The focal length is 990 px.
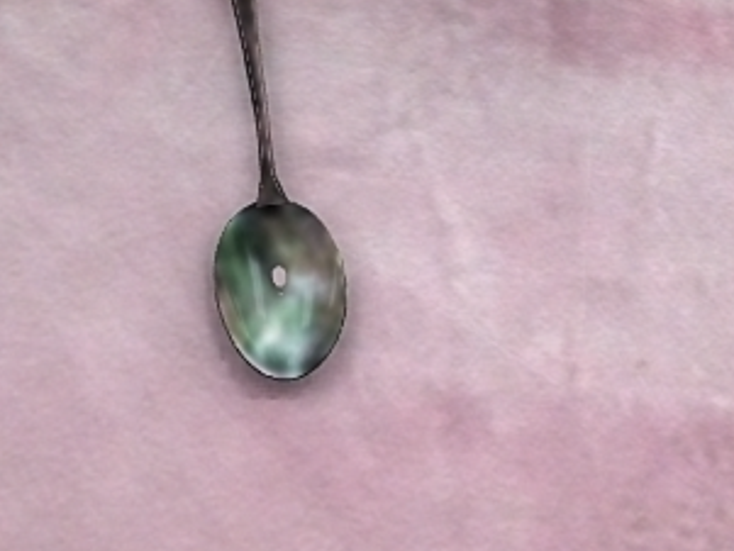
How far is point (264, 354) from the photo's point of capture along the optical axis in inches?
11.17

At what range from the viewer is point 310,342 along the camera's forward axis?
0.287 metres

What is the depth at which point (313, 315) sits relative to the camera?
291mm

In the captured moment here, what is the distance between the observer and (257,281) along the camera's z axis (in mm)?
294

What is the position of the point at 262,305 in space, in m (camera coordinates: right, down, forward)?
(-0.030, 0.009, 0.291)

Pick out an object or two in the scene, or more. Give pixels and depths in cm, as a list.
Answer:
- metal spoon [284, 232]: 29.8 cm

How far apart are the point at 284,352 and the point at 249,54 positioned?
9.2cm

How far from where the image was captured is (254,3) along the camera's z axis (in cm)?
31.2

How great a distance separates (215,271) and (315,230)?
0.031 meters

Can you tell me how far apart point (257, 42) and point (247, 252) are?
6.6cm

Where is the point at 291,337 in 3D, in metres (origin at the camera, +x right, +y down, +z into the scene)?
(-0.021, 0.018, 0.288)

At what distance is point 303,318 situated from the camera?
0.291 m

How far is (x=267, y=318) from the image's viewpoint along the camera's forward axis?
0.290 m

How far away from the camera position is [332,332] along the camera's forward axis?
0.286m
